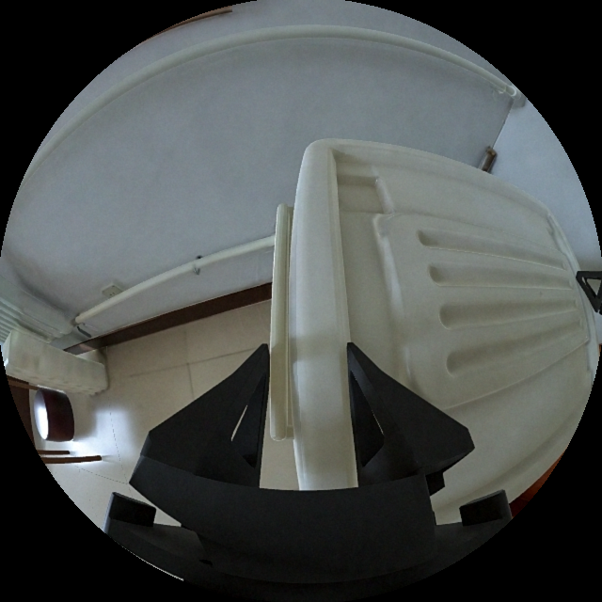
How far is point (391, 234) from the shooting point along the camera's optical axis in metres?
0.14

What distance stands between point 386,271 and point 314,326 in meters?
0.07

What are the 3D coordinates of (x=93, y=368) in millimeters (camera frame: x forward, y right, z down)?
(665, -1080, 350)

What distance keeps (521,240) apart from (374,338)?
23.0 centimetres

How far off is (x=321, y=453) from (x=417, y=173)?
262 millimetres

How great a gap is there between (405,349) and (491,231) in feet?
0.54

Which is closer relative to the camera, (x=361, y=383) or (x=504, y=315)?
(x=361, y=383)

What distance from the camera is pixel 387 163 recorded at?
0.18m

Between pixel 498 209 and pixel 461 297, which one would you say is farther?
pixel 498 209

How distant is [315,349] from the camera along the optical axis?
10.3 cm

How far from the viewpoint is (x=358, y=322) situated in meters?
0.12

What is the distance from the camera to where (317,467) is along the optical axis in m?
0.08

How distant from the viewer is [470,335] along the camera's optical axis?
10.7 centimetres

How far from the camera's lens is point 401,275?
0.12 meters

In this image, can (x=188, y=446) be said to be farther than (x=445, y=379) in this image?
No

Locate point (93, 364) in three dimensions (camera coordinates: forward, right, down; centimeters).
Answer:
(67.5, -108.7, 33.3)

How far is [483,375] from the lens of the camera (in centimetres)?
9.6

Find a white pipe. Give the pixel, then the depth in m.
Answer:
[162, 277], 0.490 m
